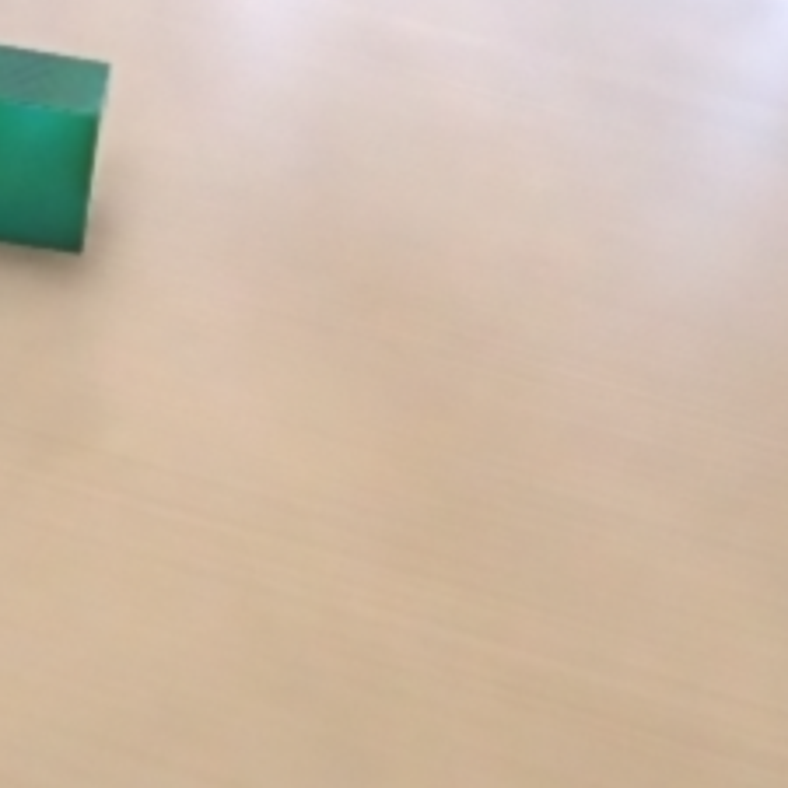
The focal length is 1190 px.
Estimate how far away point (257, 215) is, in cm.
18.0
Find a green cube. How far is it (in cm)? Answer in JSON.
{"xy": [29, 187], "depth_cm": 15.4}
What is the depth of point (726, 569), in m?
0.126
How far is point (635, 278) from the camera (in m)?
0.184
